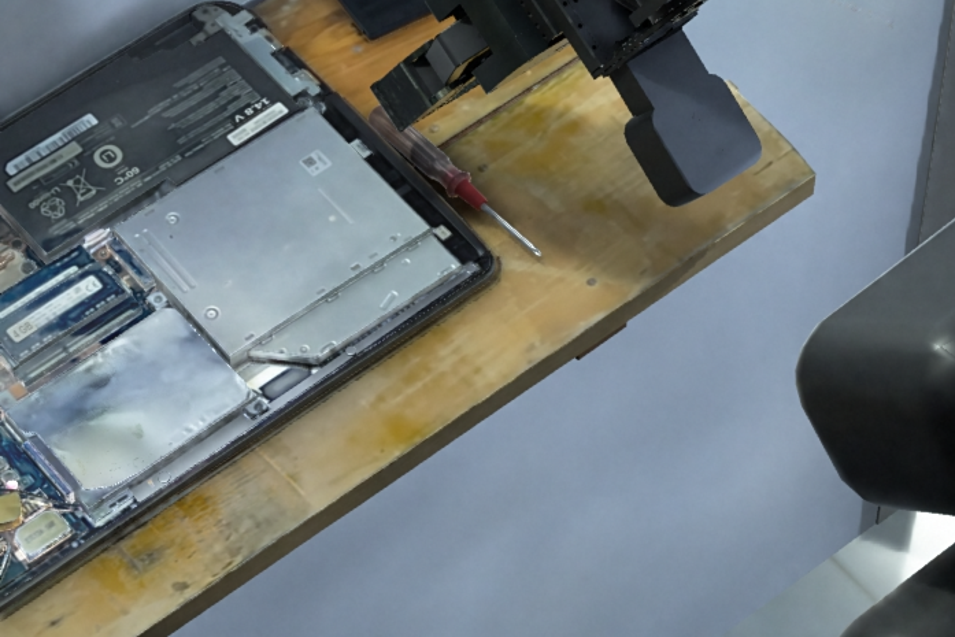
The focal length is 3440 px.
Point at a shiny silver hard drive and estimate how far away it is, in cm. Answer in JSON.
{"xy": [71, 425], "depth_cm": 168.7}
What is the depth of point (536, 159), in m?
1.81
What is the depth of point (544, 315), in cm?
174.7
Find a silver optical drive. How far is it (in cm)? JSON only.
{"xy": [335, 221], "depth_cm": 175.6}
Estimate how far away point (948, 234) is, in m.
1.25
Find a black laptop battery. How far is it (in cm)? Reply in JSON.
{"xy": [158, 137], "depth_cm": 178.8}
